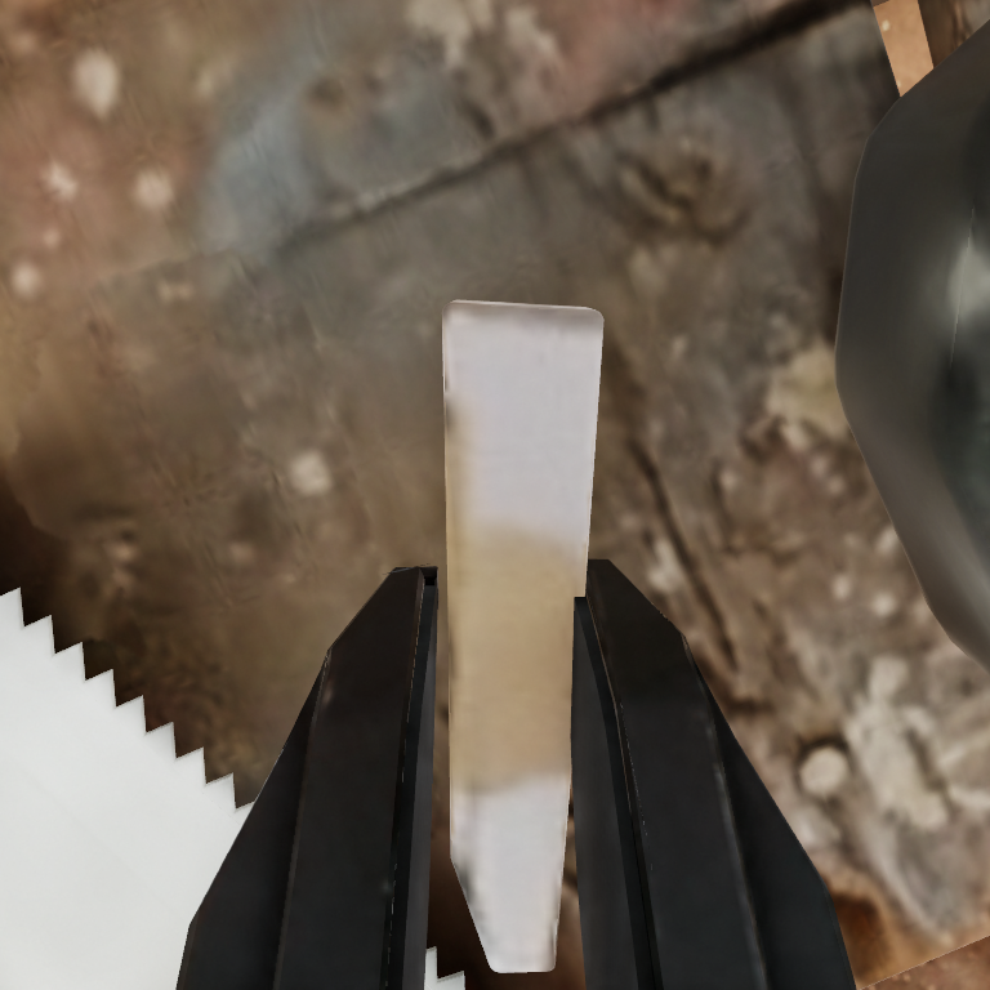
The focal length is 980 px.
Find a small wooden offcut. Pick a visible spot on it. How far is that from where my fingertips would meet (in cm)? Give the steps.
Where the fingertips would meet: at (511, 573), depth ≈ 10.8 cm
Small wooden offcut: at (522, 453), depth ≈ 9.6 cm
Ahead = object depth - fingertip depth = 9.6 - 10.8 = -1.2 cm
Right of the fingertips ≈ 0.1 cm
Down from the fingertips ≈ -1.3 cm
Total distance = √(ahead² + right² + down²) = √((-1.2)² + 0.1² + (-1.3)²) = 1.8 cm
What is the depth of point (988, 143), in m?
0.09
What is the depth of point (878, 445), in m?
0.12
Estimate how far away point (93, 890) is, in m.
0.13
